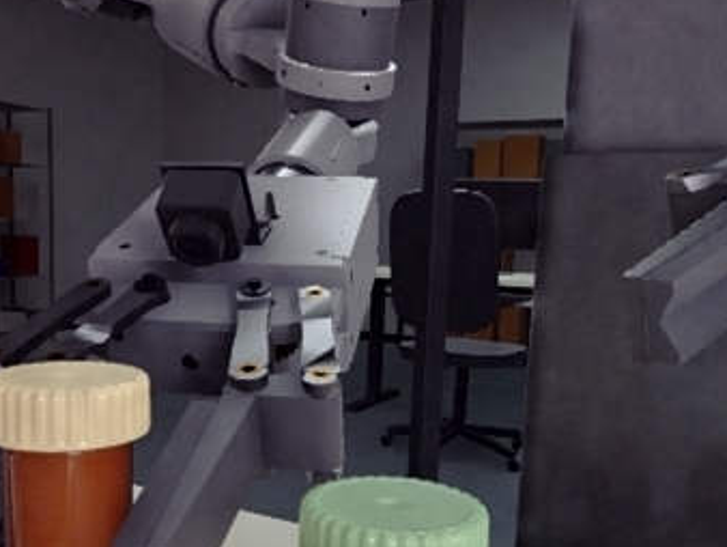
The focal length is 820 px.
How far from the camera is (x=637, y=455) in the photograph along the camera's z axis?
18.65 inches

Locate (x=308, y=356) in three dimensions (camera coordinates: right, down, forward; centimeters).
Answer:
(-1.5, 2.2, 21.8)

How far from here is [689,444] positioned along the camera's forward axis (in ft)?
1.51

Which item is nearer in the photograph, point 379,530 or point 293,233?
point 379,530

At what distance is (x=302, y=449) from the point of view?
8.43 inches

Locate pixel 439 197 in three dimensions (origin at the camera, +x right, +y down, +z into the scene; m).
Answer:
(0.121, -0.121, 1.354)

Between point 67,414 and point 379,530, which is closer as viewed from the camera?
point 379,530

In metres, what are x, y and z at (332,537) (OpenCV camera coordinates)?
(-0.005, 0.044, 0.133)

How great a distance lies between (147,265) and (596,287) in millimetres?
296

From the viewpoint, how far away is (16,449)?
152mm

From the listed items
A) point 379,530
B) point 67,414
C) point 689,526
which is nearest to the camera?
point 379,530

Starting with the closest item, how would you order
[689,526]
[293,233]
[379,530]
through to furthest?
[379,530], [293,233], [689,526]

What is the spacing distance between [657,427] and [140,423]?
0.37 metres

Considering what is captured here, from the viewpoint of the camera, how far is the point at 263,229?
289 mm

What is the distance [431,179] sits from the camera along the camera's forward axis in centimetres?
135.8

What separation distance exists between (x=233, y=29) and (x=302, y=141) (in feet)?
0.53

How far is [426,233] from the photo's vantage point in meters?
1.37

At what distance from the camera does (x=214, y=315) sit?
9.87 inches

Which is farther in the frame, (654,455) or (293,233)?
(654,455)

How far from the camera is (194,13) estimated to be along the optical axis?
542mm

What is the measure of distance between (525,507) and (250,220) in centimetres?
32.0

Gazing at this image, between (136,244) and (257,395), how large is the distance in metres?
0.10

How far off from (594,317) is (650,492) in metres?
0.10
